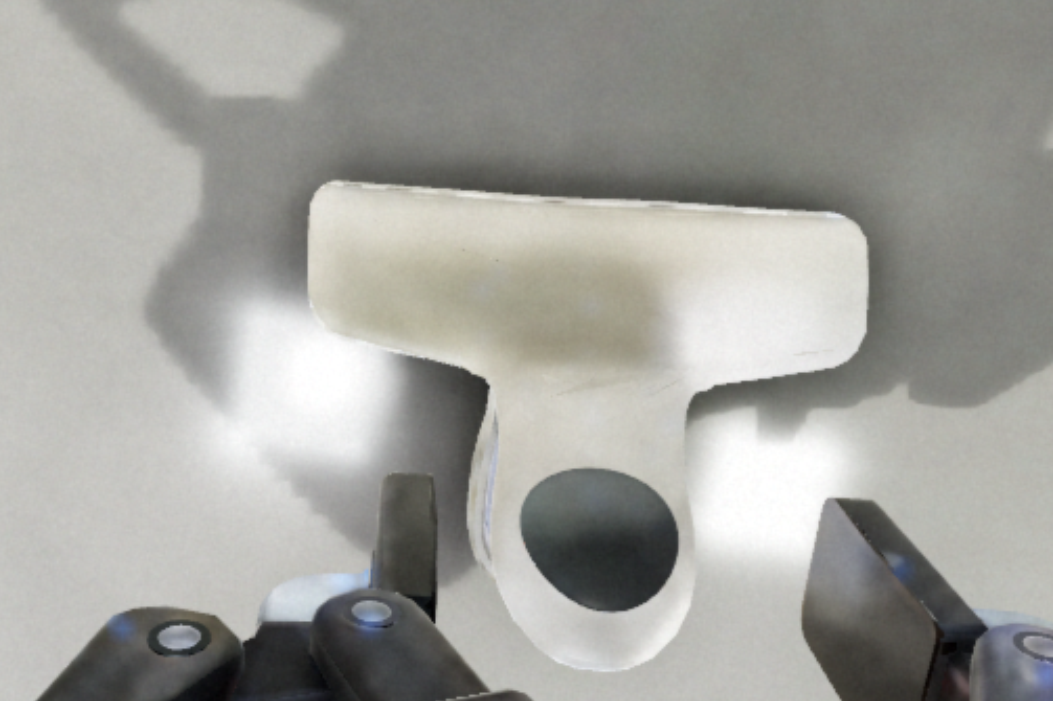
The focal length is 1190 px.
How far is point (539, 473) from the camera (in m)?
0.17
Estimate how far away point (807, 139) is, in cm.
19.3
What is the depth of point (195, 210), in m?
0.20
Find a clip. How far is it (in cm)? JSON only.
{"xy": [597, 386], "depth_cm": 18.1}
